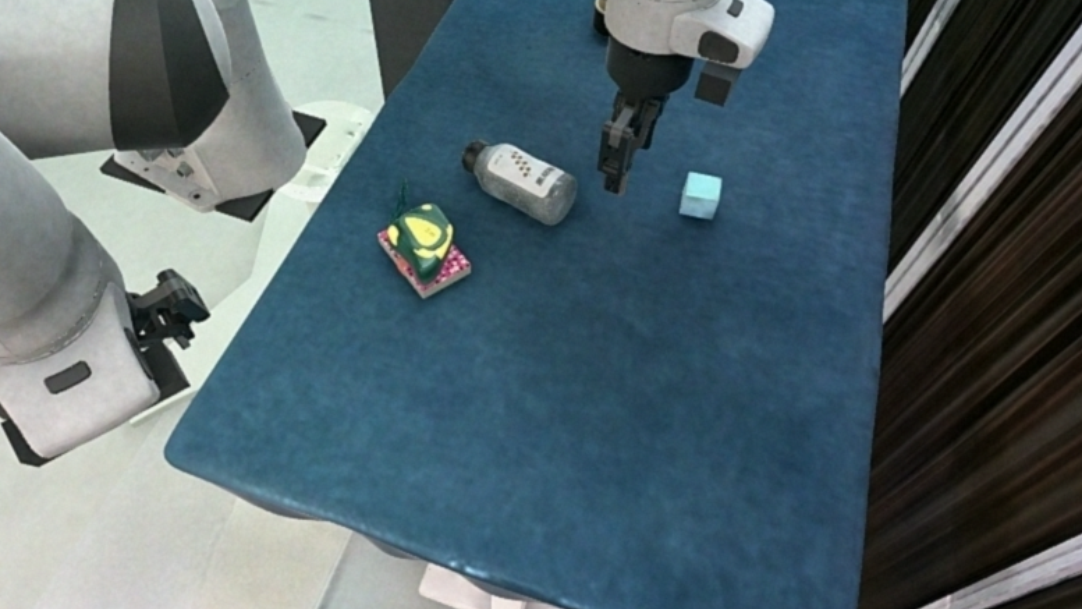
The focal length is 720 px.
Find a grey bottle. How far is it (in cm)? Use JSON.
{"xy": [522, 186], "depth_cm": 76.8}
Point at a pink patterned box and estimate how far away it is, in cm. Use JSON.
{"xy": [450, 272], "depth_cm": 74.5}
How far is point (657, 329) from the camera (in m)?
0.723
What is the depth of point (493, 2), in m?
1.038
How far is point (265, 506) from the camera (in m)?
0.655
